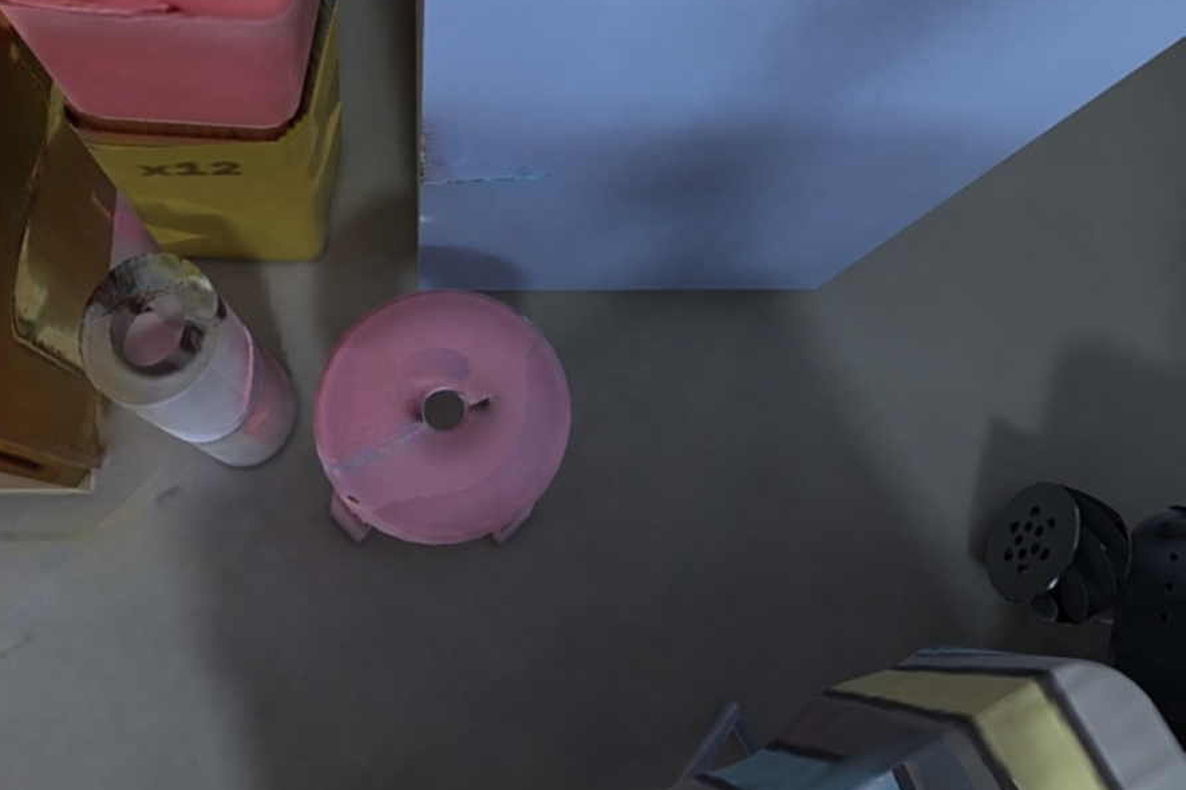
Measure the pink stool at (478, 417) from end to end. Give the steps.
True size ≈ 22.3 cm
Edge pixels: (313, 417), (569, 417)
Size in pixels = 569 - 313 = 256 px
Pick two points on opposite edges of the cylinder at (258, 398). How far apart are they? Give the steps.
True size ≈ 12.0 cm
Edge pixels: (225, 463), (277, 361)
Size in pixels = √((277 - 225)² + (463 - 361)²) = 114 px
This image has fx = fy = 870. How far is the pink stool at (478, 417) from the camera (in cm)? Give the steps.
Depth = focal length × true size / size in pixels = 870 × 22.3 / 256 = 75.8 cm
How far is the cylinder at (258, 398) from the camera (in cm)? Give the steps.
Depth = focal length × true size / size in pixels = 870 × 12.0 / 114 = 91.6 cm
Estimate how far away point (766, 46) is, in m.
0.564
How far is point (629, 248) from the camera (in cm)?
92.4
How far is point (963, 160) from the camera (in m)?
0.744
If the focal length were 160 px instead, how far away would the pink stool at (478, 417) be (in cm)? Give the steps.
Depth = focal length × true size / size in pixels = 160 × 22.3 / 256 = 13.9 cm
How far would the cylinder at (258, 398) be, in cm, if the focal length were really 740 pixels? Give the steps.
Depth = focal length × true size / size in pixels = 740 × 12.0 / 114 = 77.9 cm
